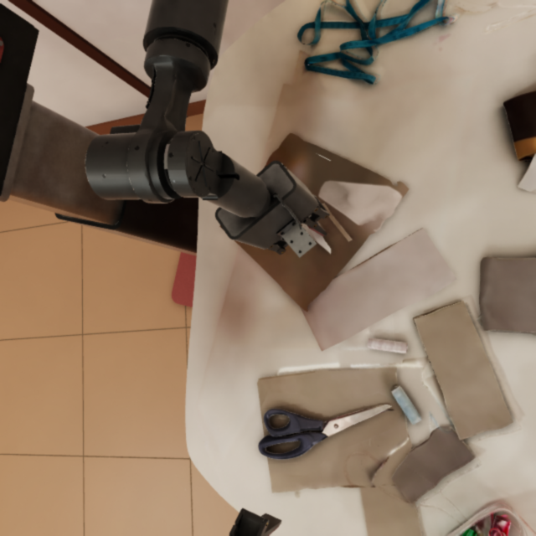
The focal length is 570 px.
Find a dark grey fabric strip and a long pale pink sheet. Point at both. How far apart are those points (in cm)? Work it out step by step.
Dark grey fabric strip: pixel (420, 461), depth: about 77.0 cm
Long pale pink sheet: pixel (346, 306), depth: about 83.4 cm
Offset across the image: about 22.5 cm
Depth offset = 83.4 - 77.0 = 6.4 cm
Total distance = sqrt(offset across the image^2 + depth offset^2) = sqrt(22.5^2 + 6.4^2) = 23.4 cm
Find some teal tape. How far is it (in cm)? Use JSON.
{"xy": [369, 79], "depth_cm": 84.9}
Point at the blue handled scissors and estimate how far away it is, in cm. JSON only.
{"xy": [300, 422], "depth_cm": 82.8}
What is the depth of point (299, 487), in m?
0.829
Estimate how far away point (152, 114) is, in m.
0.498
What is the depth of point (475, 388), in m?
0.755
